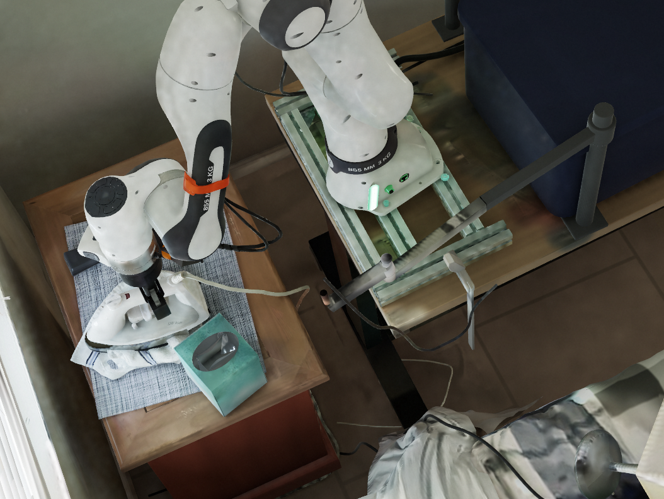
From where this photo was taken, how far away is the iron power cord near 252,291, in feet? 7.2 ft or so.
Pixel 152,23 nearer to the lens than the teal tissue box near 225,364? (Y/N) N
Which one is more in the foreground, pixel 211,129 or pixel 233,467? Going with pixel 211,129.
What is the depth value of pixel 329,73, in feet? Maybe 6.1 ft.
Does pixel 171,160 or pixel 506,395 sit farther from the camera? Pixel 506,395 lies farther out.
